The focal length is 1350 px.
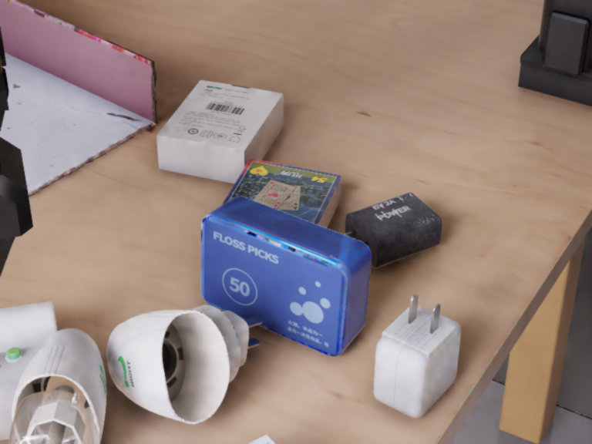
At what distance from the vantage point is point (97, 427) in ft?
2.052

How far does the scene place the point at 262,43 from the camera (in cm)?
99.6

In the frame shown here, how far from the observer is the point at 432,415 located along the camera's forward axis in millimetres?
677

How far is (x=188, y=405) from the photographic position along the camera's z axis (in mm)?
667

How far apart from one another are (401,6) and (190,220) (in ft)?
1.068

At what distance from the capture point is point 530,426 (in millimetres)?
1198

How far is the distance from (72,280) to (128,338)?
118 mm

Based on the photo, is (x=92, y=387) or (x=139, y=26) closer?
(x=92, y=387)

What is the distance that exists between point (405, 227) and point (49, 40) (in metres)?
0.312

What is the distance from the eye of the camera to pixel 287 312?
0.713 metres

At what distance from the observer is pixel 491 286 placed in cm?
76.4

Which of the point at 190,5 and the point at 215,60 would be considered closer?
the point at 215,60

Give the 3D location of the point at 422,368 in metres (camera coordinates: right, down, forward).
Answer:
(0.061, 0.071, 0.651)

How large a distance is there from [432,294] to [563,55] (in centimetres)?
24.0

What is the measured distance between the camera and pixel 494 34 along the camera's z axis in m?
1.014

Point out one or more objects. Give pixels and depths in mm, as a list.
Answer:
- white plug-in vaporizer [160, 349]: 631 mm
- white carton box [237, 136]: 840 mm
- black charger plug [382, 222]: 775 mm
- white charger plug [419, 333]: 663 mm
- blue plastic box [245, 268]: 715 mm

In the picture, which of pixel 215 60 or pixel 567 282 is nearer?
pixel 215 60

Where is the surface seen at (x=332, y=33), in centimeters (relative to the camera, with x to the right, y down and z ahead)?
(2.8, -14.2, 101.1)
